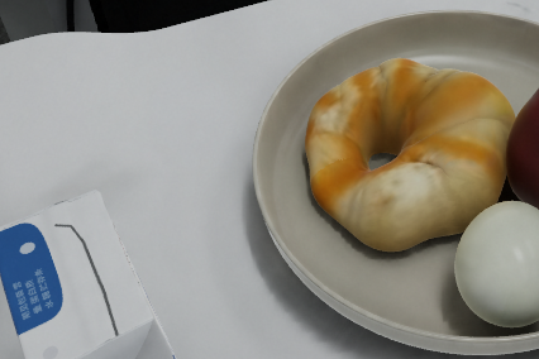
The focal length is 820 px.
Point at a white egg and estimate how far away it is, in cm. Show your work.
Location: (511, 240)
Opposite edges: (510, 201), (510, 327)
Size in the image = 327 − 201 = 126 px
Physical size ≈ 5.3 cm
Depth = focal length × physical size ÷ size in the image = 820 × 5.3 ÷ 126 = 34.5 cm
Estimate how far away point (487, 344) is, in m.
0.330
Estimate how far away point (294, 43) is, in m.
0.505
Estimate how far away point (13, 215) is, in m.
0.414
